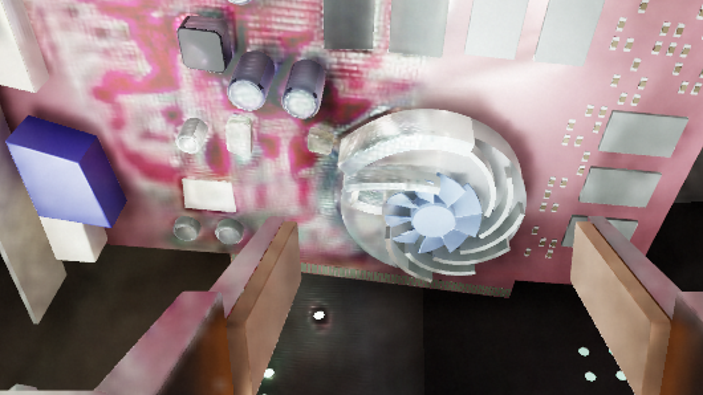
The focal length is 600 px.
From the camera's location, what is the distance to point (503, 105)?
134 millimetres

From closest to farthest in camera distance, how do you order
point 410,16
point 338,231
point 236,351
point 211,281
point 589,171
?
point 236,351
point 410,16
point 589,171
point 338,231
point 211,281

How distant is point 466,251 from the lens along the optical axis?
0.147m

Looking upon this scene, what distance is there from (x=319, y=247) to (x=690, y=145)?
0.098 m

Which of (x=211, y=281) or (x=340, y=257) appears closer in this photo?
(x=340, y=257)

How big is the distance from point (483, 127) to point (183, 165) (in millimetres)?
73

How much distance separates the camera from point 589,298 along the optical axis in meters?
0.121

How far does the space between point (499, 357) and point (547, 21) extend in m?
0.091

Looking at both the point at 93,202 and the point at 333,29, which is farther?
the point at 93,202

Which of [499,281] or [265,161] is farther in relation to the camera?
[499,281]

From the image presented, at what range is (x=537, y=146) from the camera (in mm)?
140

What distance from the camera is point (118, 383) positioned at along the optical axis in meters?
0.072

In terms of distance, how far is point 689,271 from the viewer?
0.585 ft

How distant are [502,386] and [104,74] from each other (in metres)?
0.123

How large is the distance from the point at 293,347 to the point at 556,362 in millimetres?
74

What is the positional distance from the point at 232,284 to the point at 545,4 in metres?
0.081

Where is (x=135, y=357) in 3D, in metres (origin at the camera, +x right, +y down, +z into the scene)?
(-0.027, 0.020, 0.077)

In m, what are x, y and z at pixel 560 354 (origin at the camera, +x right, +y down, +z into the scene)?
(0.058, 0.044, 0.161)

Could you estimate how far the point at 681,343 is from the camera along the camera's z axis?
0.278ft

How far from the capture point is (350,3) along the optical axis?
12.1cm

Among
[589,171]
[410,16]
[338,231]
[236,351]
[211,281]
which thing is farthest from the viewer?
[211,281]

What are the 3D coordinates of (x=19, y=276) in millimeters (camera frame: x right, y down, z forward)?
(-82, 20, 158)

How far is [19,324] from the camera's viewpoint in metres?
0.178
